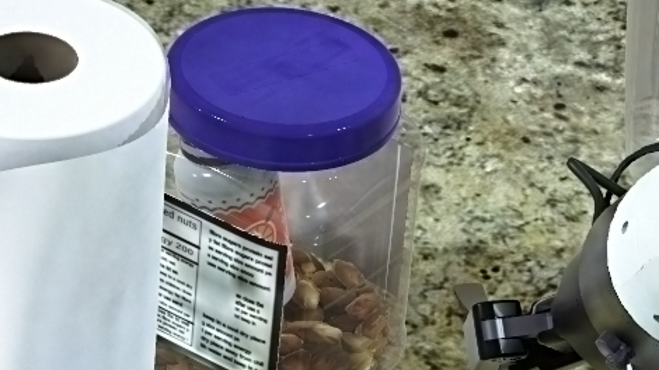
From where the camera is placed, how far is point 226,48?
2557 millimetres

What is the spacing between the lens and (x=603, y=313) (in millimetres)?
2362

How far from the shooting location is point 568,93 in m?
2.87

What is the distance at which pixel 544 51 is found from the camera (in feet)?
9.53

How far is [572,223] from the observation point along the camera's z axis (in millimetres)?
2767

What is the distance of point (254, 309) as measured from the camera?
254.5 cm

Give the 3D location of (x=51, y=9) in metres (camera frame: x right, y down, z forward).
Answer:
(-0.124, -0.078, 2.373)

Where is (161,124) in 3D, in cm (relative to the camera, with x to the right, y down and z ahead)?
(-7.3, -2.7, 231.3)

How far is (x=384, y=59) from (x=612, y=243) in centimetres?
25.8

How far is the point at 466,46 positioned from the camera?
2.90 m

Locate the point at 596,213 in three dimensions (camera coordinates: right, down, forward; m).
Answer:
(0.121, 0.013, 2.406)

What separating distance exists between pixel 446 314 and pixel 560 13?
30.5cm

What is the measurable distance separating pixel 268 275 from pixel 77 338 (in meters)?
0.22

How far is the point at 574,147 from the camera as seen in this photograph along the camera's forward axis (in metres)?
2.83

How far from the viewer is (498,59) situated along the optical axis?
9.496 feet

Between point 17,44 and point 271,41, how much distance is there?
0.23 m
